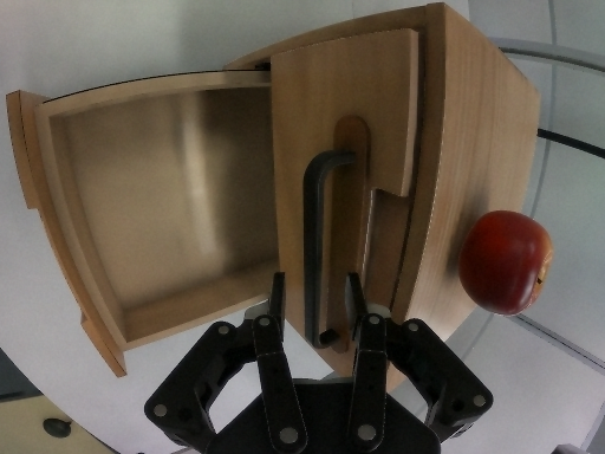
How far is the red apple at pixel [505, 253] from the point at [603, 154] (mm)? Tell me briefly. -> That's roughly 789 mm.
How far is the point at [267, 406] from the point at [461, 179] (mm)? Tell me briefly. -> That's roughly 163 mm.
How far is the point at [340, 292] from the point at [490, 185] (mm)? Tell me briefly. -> That's roughly 161 mm.
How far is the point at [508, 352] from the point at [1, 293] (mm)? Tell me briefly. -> That's roughly 1475 mm.
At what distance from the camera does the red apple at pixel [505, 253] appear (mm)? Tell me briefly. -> Depth: 149 mm.
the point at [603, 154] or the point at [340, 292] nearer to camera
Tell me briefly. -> It's the point at [340, 292].
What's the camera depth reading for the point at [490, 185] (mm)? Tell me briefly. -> Close to 198 mm.
